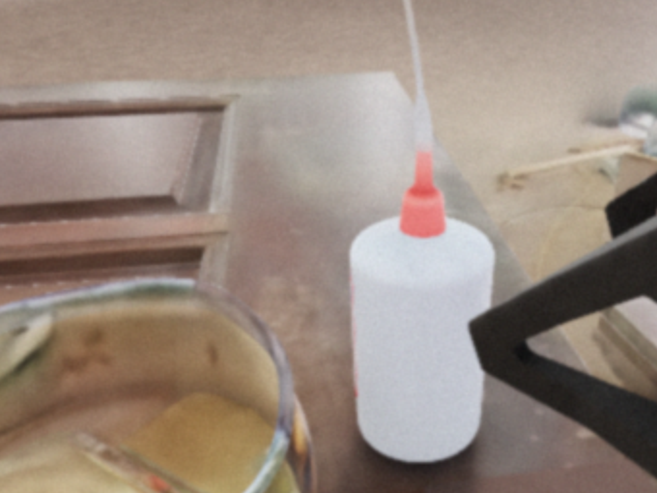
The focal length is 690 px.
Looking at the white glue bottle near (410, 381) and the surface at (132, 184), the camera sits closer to the white glue bottle near (410, 381).
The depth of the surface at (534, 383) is 16 centimeters.
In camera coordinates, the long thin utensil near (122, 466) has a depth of 28 centimeters.
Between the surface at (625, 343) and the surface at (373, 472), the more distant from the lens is the surface at (625, 343).
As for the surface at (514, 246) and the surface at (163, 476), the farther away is the surface at (514, 246).
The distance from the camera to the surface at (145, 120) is 73 centimeters.
